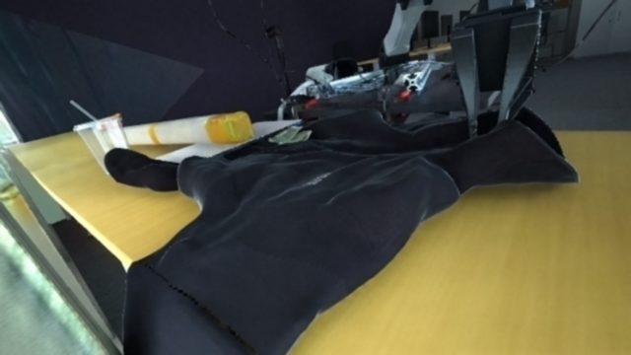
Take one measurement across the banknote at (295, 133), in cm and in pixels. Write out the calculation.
Real size: about 9.7 cm
Edge pixels: (268, 138), (311, 131)
Apparent size = sqrt((311 - 268)^2 + (138 - 131)^2) = 44 px
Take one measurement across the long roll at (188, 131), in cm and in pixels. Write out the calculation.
Real size: about 6.0 cm
Edge pixels: (187, 118), (190, 143)
Apparent size = sqrt((190 - 187)^2 + (143 - 118)^2) = 25 px
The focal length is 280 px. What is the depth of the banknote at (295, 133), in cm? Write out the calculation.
Distance = focal length * real size / apparent size = 280 * 9.7 / 44 = 61.7 cm
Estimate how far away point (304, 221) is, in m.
0.234
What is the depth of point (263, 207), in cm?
27.8
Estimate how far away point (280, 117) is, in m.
0.761
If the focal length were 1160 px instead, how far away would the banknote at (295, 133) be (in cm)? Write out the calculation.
Distance = focal length * real size / apparent size = 1160 * 9.7 / 44 = 255.7 cm
